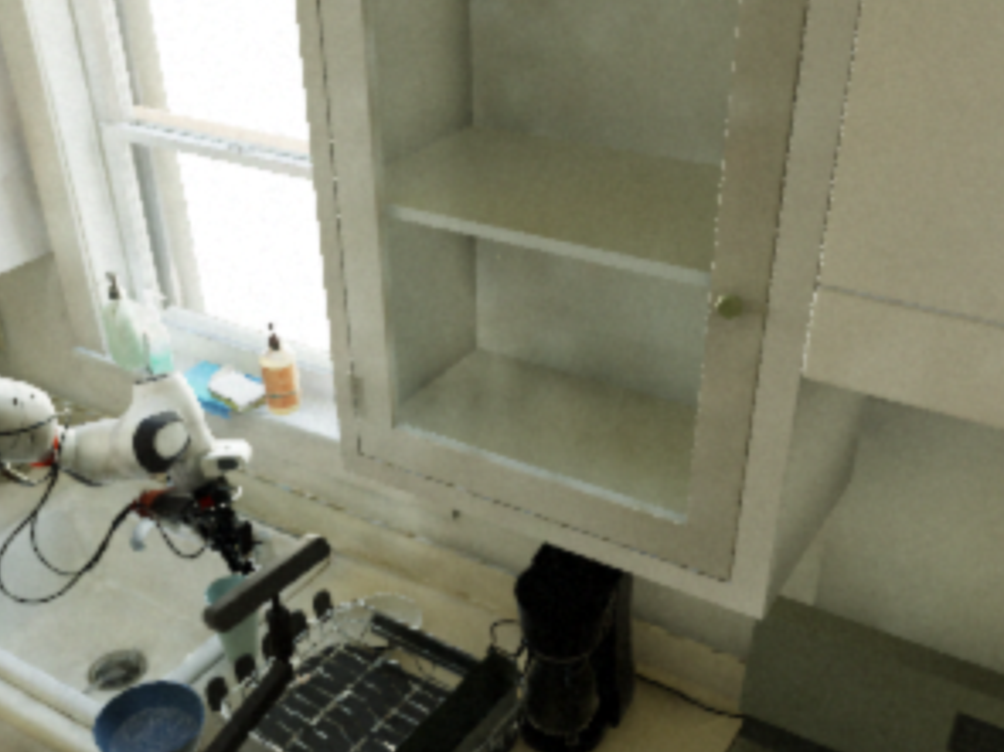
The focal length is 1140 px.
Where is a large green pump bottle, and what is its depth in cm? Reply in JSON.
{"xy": [131, 324], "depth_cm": 223.9}
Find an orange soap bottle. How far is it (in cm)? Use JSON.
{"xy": [284, 365], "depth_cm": 207.5}
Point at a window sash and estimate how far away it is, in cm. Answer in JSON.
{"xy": [114, 151], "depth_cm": 216.6}
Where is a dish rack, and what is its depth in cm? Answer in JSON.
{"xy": [427, 644], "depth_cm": 183.6}
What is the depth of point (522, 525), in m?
1.463
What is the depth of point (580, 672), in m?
1.707
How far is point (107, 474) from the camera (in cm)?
169.2
